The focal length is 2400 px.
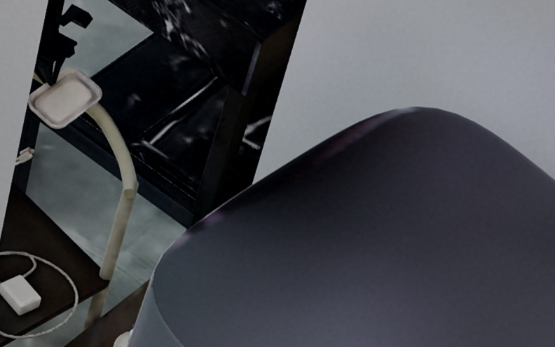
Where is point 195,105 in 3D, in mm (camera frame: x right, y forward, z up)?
(-170, 4958, 140)

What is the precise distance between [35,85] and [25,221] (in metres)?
0.403

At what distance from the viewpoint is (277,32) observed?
174.75 inches

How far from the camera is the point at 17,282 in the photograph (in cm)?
440.9

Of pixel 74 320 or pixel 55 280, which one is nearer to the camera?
pixel 55 280

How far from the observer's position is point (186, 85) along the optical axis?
4.993m

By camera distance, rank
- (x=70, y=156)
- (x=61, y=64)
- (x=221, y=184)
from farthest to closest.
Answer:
(x=70, y=156) → (x=221, y=184) → (x=61, y=64)

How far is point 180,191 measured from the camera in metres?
4.800

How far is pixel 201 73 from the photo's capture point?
5029mm

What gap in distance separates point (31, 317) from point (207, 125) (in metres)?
0.714

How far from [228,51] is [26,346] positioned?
838 mm

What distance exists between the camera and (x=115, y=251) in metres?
4.438

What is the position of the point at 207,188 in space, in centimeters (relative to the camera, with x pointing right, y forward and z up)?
(-13.8, 470.5, -3.0)

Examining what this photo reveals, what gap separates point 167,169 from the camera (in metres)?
4.809

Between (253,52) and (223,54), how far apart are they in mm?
76

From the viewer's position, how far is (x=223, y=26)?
444.8 cm

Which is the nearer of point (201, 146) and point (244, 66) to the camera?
point (244, 66)
